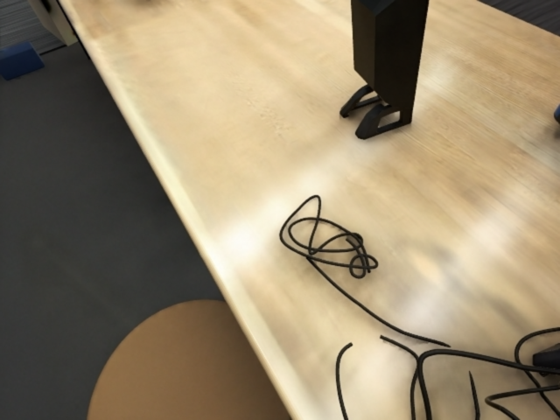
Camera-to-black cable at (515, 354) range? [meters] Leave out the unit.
0.279

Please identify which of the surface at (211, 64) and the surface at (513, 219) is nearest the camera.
surface at (513, 219)

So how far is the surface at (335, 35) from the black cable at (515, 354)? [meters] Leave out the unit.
0.497

